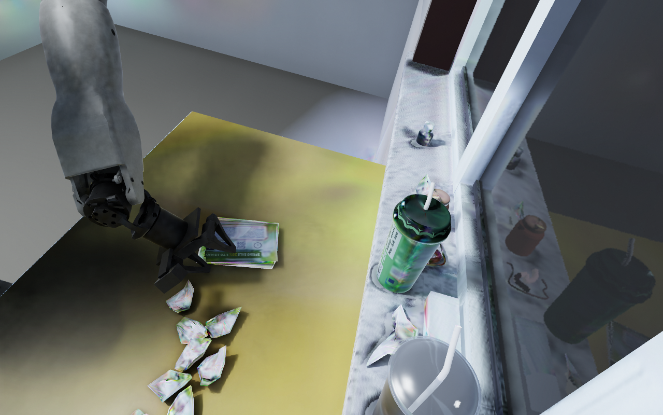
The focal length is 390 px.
1. how far is the point at column 123, row 347 from the crumpled paper at column 223, row 320 in real life
(Unit: cm) No need to be exact. Return JSON.
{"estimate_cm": 16}
2. Which of the two, the crumpled paper at column 223, row 320 or the green takeaway cup at column 393, row 276, is further from the camera? Return JSON.
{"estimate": "crumpled paper"}
3. From where this photo was taken, how far away is the point at column 123, row 347? (Unit: cm) No need to be exact. Return JSON.
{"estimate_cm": 63}
4. Compared with the point at column 1, row 161, is the point at column 560, row 262 farther from the camera? Return JSON.
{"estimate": false}
